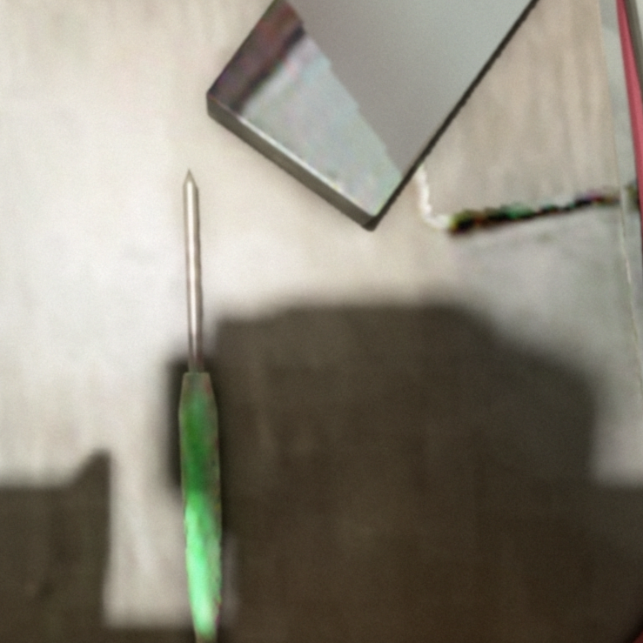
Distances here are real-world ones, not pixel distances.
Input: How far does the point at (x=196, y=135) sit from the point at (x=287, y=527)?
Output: roughly 8.7 centimetres
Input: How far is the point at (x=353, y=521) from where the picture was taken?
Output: 21.1 centimetres, roughly.
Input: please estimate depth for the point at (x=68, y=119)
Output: I'd say 20.4 centimetres.
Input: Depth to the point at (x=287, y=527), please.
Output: Somewhere near 20.9 centimetres.
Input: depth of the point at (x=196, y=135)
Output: It's 20.7 centimetres away.
